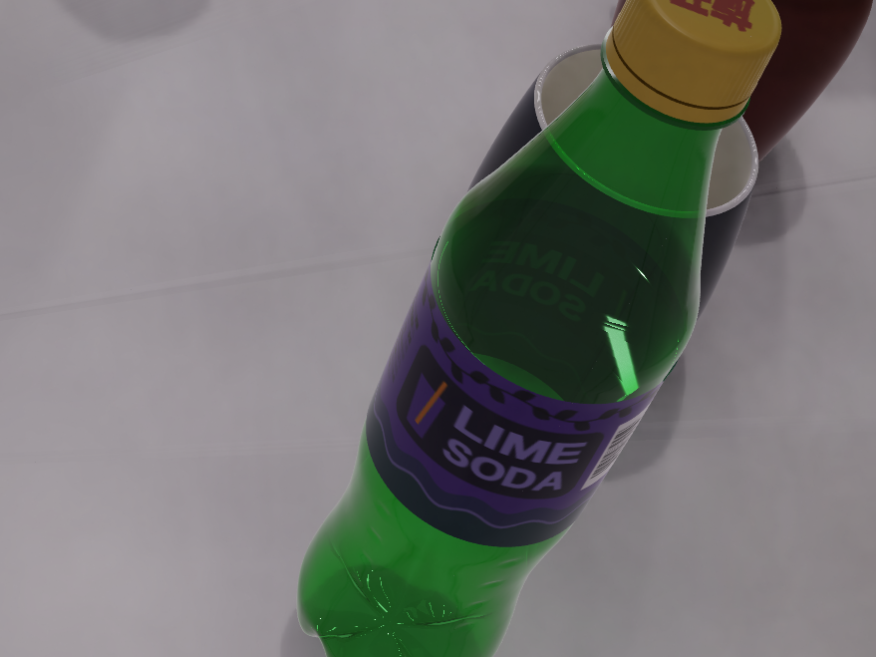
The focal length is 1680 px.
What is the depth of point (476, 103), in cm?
66.5
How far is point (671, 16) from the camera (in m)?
0.314
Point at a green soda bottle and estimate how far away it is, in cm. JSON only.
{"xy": [462, 382], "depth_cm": 37.5}
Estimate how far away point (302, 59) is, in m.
0.651
